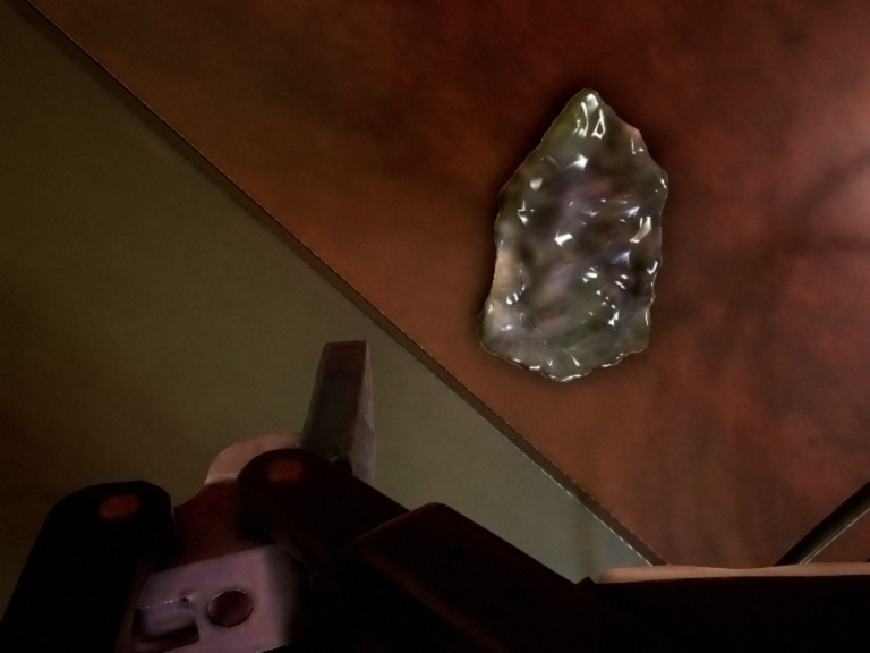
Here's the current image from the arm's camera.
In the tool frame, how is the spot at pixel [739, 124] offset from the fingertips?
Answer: It's 3.7 cm to the right, 2.8 cm up and 6.2 cm forward.
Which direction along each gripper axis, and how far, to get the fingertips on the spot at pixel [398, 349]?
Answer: The fingertips will meet the spot at pixel [398, 349] after a gripper-frame move of 4.1 cm to the left, 2.6 cm down and 5.8 cm forward.
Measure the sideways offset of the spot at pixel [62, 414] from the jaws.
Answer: Around 12.5 cm to the left.
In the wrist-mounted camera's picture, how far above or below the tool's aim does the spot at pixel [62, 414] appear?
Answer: Roughly 4.3 cm down.
